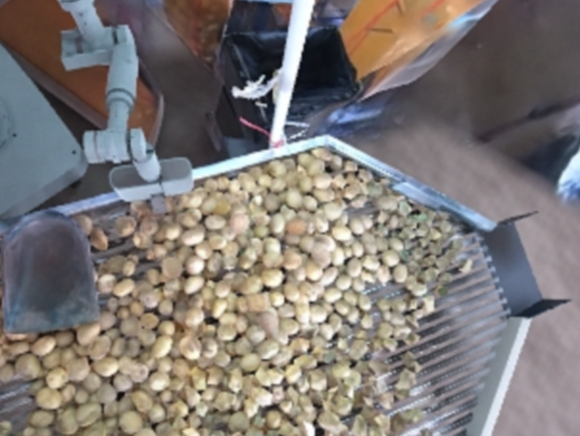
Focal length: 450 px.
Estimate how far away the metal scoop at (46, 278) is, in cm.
95.2
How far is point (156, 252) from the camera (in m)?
1.029
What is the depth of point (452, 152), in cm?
233.6
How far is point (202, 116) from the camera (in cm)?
207.4
